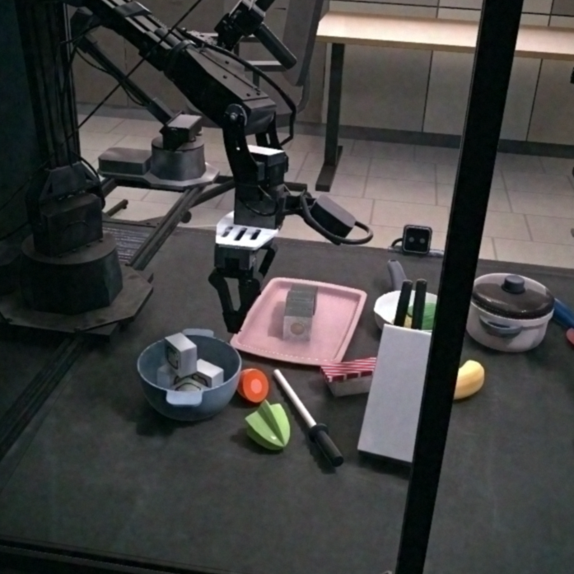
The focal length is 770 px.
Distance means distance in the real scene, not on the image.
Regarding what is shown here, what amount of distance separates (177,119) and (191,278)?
44.3 centimetres

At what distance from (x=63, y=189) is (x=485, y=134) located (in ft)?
2.205

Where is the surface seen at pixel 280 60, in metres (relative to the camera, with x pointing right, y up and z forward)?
(-0.012, 0.413, 1.402)

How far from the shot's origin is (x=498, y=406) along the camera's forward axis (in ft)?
3.039

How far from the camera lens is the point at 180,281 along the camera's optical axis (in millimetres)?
1176

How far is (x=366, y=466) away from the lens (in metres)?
0.821

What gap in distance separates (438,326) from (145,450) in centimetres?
43.6

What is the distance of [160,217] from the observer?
138.5cm

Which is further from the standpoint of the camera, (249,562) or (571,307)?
(571,307)

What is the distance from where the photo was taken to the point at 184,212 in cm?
140.3

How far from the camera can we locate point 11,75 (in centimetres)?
112.0

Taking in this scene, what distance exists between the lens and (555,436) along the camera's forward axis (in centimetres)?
88.0

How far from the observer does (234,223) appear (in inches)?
31.87

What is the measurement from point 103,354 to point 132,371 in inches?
2.23

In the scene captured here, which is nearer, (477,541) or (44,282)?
(477,541)

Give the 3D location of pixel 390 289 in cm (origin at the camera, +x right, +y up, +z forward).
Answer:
(15.9, -0.4, 118.2)
